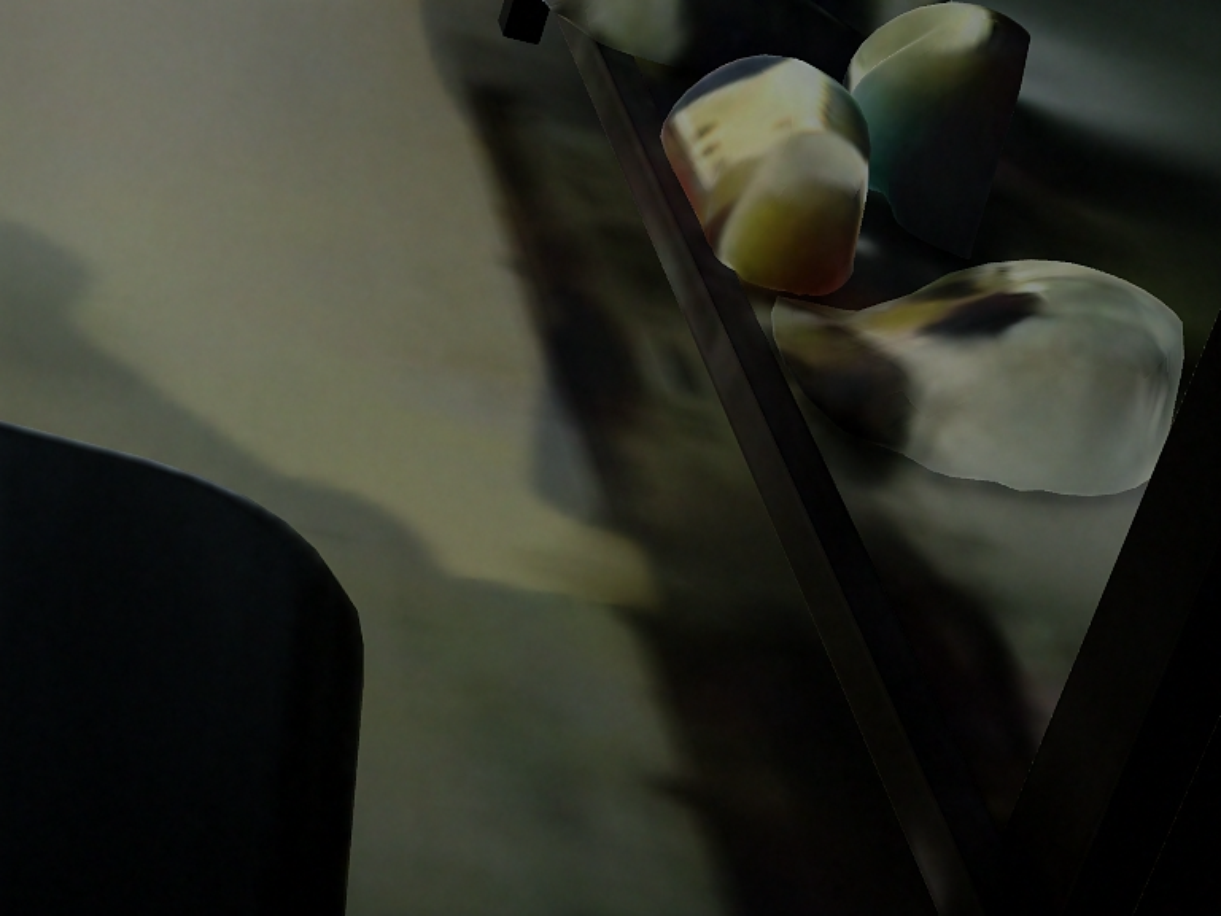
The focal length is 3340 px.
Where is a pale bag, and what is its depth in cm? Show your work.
Position in the image: (991, 388)
Edge pixels: (780, 355), (1177, 387)
Span in pixels = sqrt((1177 - 780)^2 + (387 - 355)^2) = 398 px
Physical span ≈ 18.5 cm
Distance = focal length * physical span / span in pixels = 3340 * 18.5 / 398 = 155.3 cm
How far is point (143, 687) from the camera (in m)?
0.807
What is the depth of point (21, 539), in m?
0.855
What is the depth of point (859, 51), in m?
1.807
